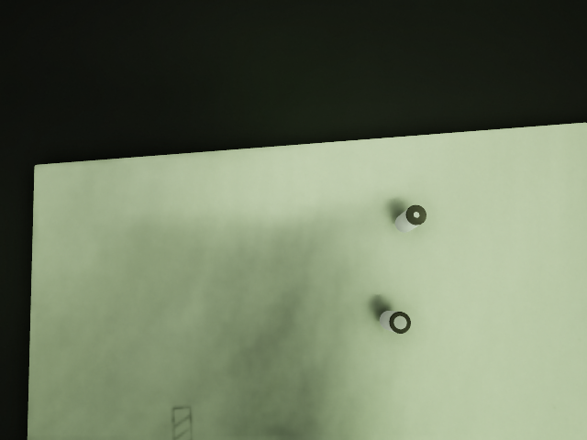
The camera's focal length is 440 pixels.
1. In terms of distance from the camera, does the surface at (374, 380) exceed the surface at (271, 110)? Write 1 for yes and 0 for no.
0
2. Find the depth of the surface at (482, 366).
6.8 in or so.
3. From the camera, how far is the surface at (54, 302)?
It's about 7.0 in away.
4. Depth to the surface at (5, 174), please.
I'd estimate 7.7 in.
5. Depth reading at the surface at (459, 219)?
The surface at (459, 219) sits about 7.2 in away.
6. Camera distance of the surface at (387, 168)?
Maybe 7.4 in.
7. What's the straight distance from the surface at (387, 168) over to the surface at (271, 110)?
Estimated: 2.3 in.
